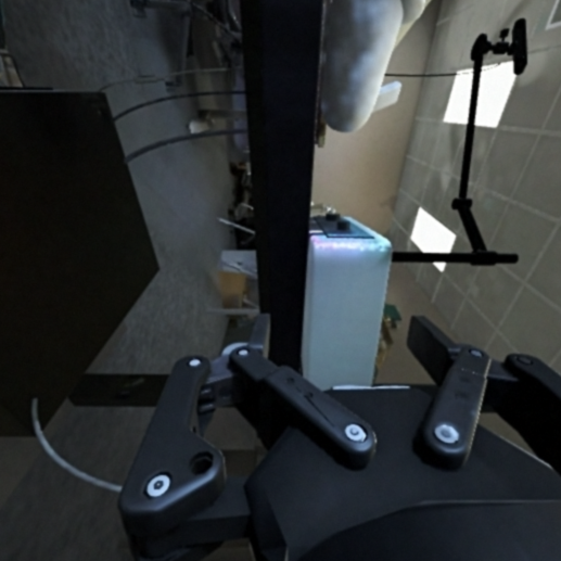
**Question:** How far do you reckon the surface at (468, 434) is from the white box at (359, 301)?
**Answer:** Estimated: 87 mm.

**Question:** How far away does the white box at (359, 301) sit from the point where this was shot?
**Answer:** Close to 152 mm.

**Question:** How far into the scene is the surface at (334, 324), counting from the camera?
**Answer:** Roughly 158 mm.

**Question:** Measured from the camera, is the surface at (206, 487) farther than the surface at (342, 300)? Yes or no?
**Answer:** No

